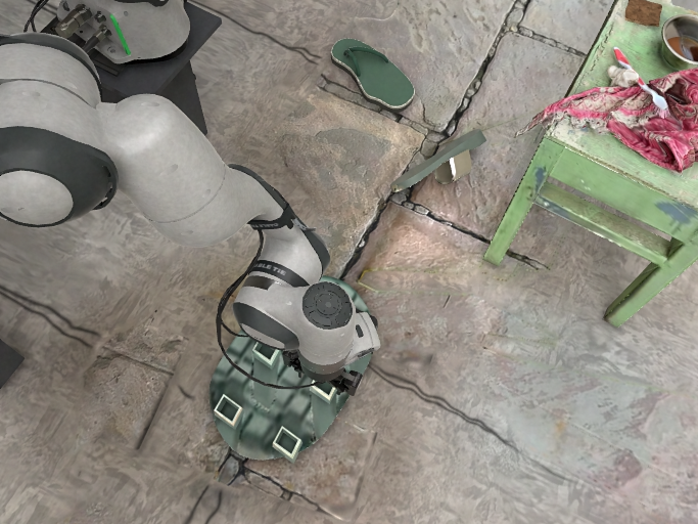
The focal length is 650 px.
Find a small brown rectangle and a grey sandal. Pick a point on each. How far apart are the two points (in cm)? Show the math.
Small brown rectangle: pixel (635, 14), depth ≈ 114.2 cm
Grey sandal: pixel (456, 153), depth ≈ 143.6 cm
Offset across the image ≈ 33.1 cm
Depth offset = 143.6 − 114.2 = 29.4 cm
Distance = √(offset across the image² + depth offset²) = √(33.1² + 29.4²) = 44.3 cm
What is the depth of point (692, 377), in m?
1.37
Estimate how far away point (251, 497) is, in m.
1.18
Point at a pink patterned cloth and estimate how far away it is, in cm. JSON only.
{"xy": [675, 133], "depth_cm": 100.1}
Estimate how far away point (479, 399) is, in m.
1.30
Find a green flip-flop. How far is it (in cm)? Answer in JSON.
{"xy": [378, 70], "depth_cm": 156.4}
